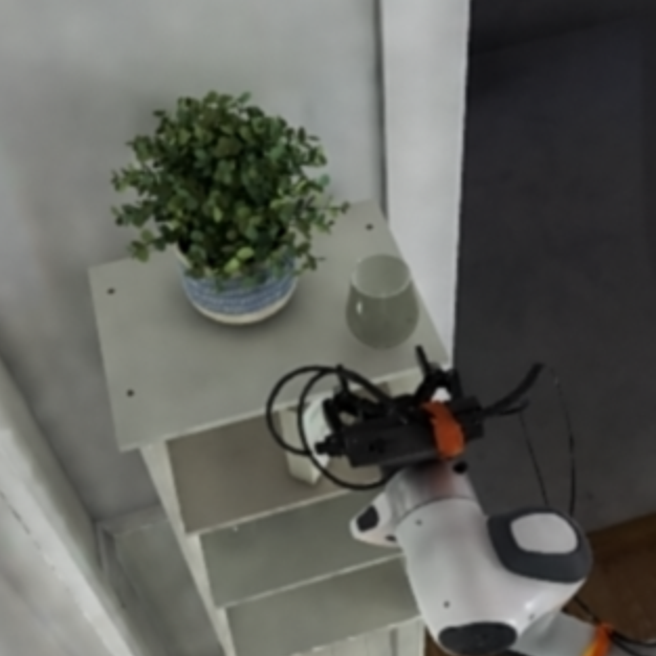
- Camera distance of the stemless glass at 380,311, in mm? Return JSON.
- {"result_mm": 1092}
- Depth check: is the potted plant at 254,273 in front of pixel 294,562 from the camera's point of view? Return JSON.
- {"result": true}
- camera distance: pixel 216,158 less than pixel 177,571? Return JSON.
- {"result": true}
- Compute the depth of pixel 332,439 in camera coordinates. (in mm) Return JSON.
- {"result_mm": 893}
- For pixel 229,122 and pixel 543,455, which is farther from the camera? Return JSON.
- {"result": "pixel 543,455"}
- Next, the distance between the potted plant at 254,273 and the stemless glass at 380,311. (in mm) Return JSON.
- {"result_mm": 152}
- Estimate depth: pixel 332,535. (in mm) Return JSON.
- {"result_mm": 1574}
